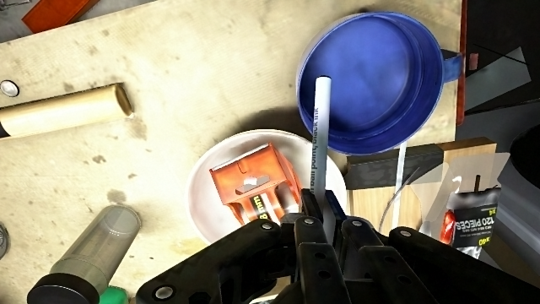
Question: What's the depth of the blue pot @ (391, 55) in this frame?
1) 24.6 centimetres
2) 47.4 centimetres
Answer: 1

Question: In terms of depth, which comes first from the camera: the clear cylinder @ (111, 247) or the white ball pen @ (321, 100)?
1) the white ball pen
2) the clear cylinder
Answer: 1

Question: What's the straight distance from the white zip tie @ (398, 173) over to the white ball pen @ (321, 100)?
1) 2.8 centimetres
2) 16.0 centimetres
3) 5.1 centimetres
4) 9.0 centimetres
Answer: 2

Question: Could you estimate how far the white zip tie @ (398, 173) is from the camera?
1) 17.7 centimetres
2) 68.0 centimetres
3) 43.4 centimetres
4) 27.7 centimetres
Answer: 4

Question: Checking: how far is the hammer @ (46, 110) from my camera right now?
1) 24.7 centimetres
2) 41.2 centimetres
Answer: 1

Question: Of point (385, 186) and point (351, 28), which sits deeper in the scene?
1) point (351, 28)
2) point (385, 186)
Answer: 2

